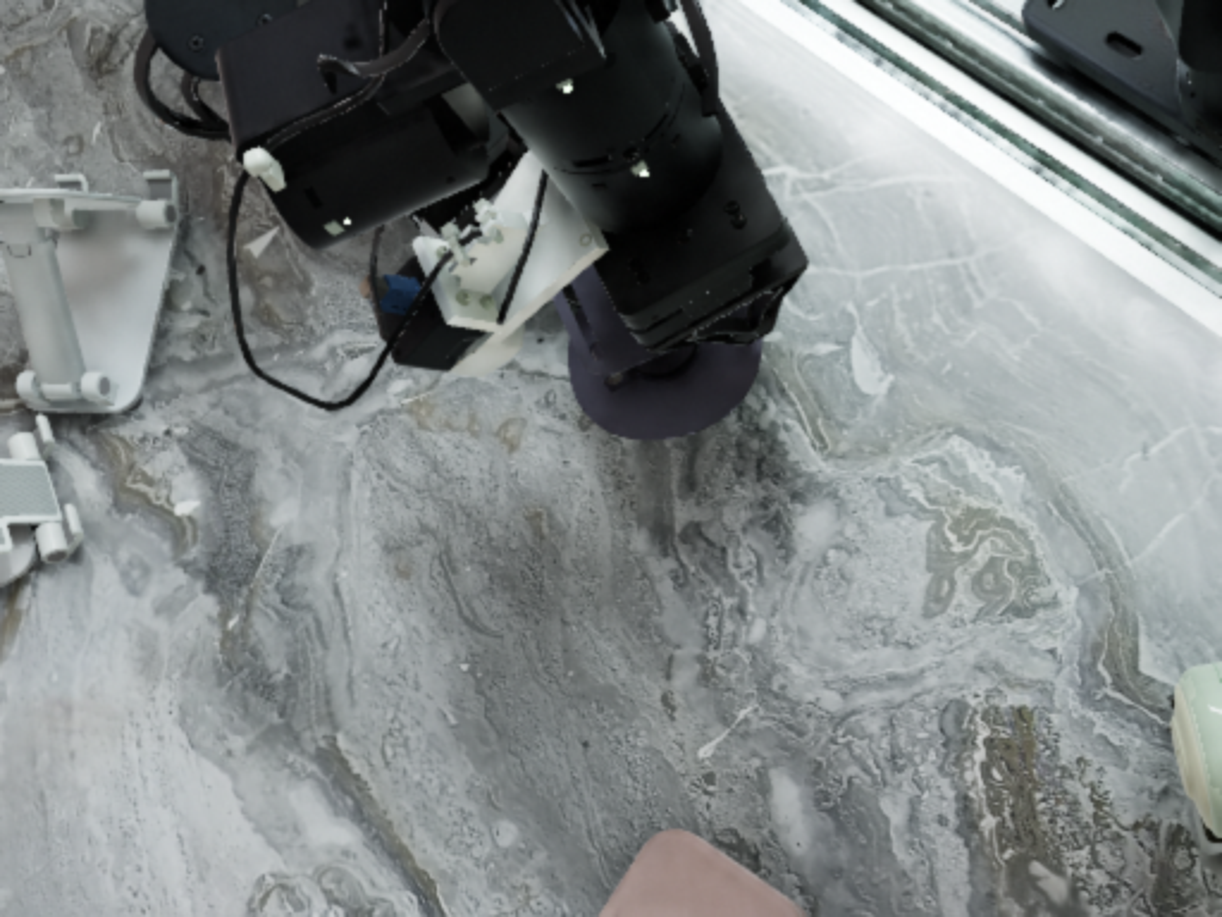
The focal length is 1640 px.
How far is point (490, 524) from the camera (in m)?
0.693
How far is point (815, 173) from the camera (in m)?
0.704
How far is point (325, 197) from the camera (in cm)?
50.5
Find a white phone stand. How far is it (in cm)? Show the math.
Pixel: (60, 533)
Edges: (41, 415), (41, 558)
Size in the image = 558 − 415 = 143 px
Physical size ≈ 6.7 cm
Distance from the camera = focal length × physical size ÷ size in the image = 1640 × 6.7 ÷ 143 = 76.8 cm
